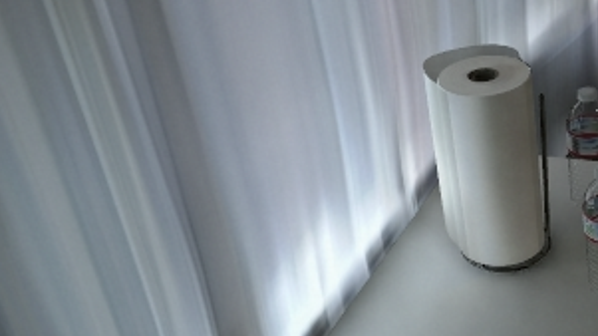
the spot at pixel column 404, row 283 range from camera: 1.28 m.
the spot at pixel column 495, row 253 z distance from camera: 1.24 m.
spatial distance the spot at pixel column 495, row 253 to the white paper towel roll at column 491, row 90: 0.25 m.
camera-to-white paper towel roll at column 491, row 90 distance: 1.13 m.
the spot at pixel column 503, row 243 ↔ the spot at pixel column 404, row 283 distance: 0.16 m.
